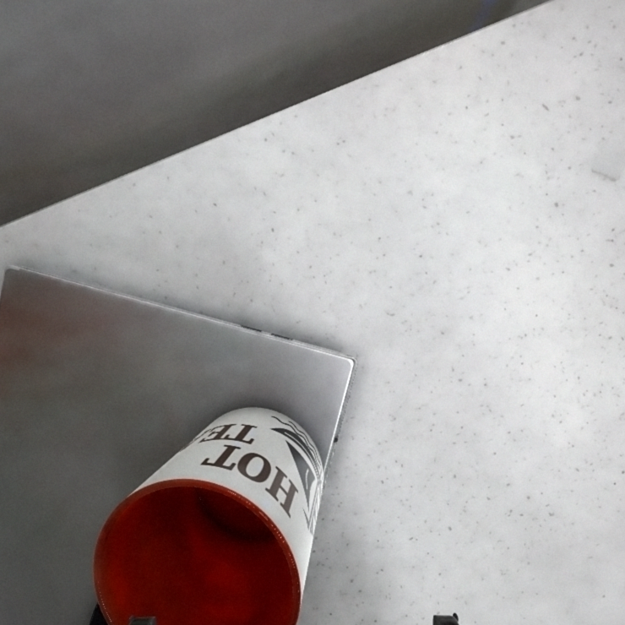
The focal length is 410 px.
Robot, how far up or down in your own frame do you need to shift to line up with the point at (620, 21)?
25.7 cm up.
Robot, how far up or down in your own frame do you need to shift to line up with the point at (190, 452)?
3.9 cm up.
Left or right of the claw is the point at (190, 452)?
Left.
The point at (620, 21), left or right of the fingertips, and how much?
17.3 cm right.
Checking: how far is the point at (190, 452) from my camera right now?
About 18.1 cm.
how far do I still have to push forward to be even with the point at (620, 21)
About 9.7 cm.
